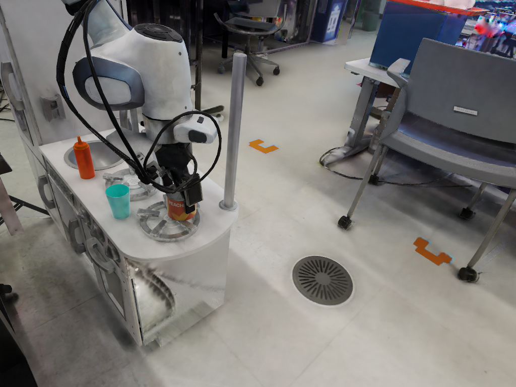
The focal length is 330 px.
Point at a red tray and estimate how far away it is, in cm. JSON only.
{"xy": [467, 11], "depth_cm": 125.6}
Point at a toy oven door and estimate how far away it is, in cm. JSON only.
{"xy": [104, 269], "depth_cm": 76.6}
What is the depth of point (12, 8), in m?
0.744
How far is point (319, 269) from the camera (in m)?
1.277
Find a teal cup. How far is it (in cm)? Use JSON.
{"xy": [121, 203], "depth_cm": 70.7}
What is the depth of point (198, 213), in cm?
76.5
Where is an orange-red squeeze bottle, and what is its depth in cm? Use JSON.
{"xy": [87, 172], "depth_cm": 82.4}
